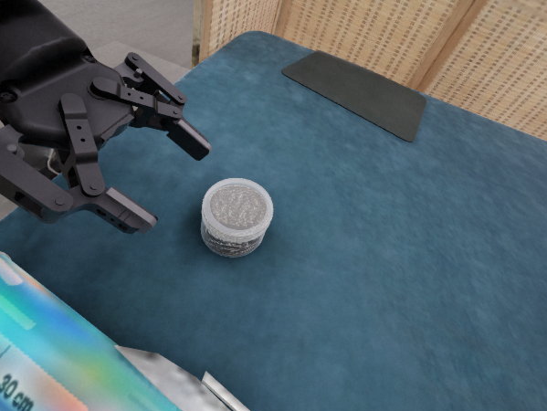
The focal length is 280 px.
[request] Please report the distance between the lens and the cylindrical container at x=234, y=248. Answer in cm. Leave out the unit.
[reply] 24.5
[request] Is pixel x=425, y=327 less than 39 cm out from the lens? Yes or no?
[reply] Yes
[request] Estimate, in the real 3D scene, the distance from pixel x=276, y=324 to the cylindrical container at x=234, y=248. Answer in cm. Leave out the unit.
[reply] 6.5
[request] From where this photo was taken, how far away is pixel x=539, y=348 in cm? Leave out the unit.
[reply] 27.6
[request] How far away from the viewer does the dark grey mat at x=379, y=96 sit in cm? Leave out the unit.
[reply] 49.5
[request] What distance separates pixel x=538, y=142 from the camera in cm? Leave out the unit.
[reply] 54.9
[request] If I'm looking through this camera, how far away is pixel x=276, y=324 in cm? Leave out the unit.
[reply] 23.8
